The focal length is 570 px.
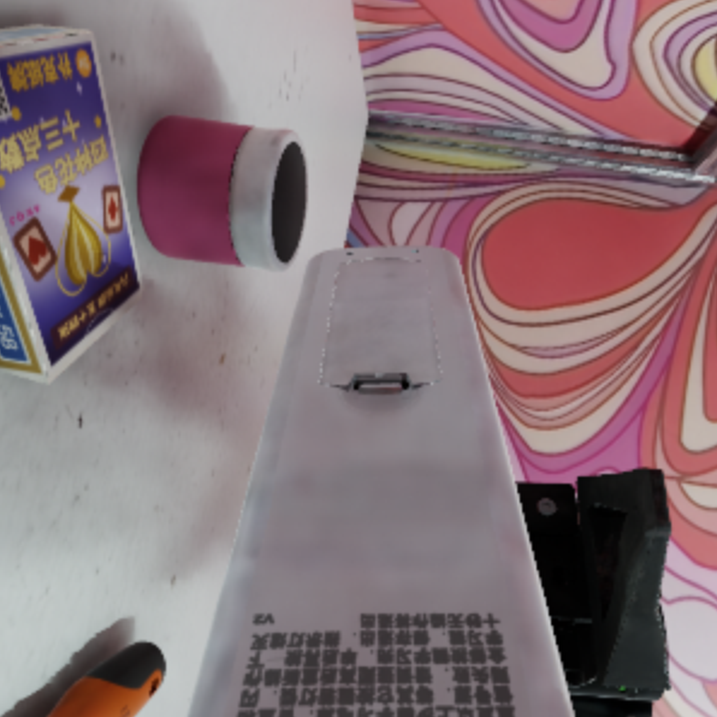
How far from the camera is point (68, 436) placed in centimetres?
22.2

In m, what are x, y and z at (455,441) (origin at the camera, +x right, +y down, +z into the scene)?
(0.018, 0.015, 0.101)

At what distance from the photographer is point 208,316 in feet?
1.090

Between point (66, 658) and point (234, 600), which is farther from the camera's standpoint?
point (66, 658)

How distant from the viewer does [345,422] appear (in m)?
0.107

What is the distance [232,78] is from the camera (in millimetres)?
316

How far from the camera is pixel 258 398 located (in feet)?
1.479

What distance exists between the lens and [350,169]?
664mm

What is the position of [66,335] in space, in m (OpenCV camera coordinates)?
(-0.090, -0.007, 0.182)

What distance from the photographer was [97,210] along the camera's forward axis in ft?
0.617

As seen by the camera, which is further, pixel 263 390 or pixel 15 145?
pixel 263 390

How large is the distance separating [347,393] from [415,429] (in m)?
0.018

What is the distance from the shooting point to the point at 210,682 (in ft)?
0.231

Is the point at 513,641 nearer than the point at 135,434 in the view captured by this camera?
Yes

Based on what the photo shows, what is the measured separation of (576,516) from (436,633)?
149 mm

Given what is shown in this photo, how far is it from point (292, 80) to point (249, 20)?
0.297ft

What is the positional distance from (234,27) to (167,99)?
8.5cm
